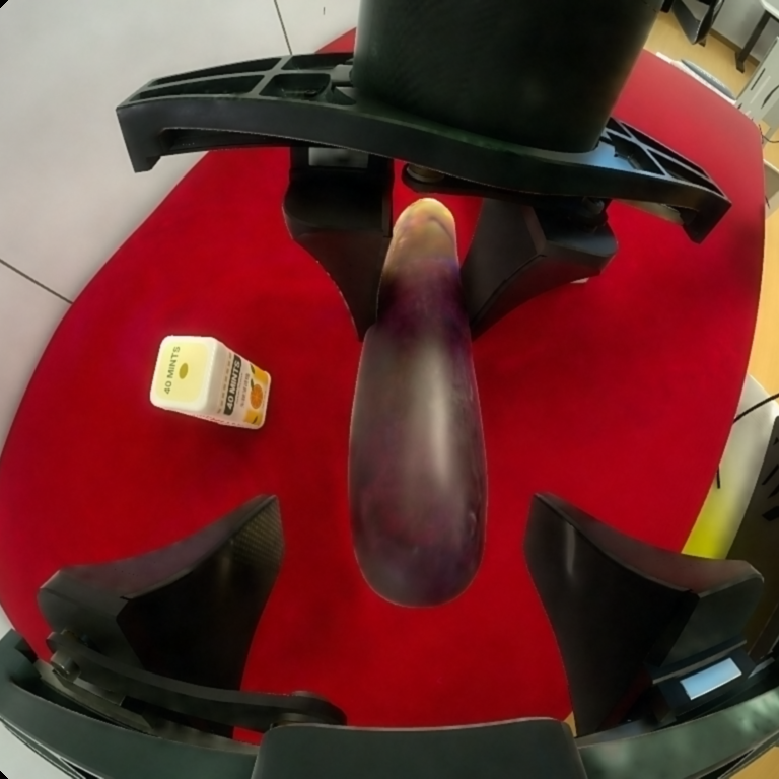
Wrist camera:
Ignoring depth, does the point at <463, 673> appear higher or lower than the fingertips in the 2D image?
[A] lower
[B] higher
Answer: A
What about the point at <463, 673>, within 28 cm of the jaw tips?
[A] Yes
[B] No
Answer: A
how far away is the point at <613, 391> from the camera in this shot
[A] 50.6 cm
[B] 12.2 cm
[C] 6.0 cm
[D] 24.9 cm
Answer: D
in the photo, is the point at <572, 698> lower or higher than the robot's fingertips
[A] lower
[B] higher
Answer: A
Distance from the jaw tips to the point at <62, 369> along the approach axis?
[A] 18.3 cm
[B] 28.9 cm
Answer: A
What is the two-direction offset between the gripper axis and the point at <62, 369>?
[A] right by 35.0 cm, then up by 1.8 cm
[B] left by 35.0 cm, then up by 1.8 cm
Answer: B
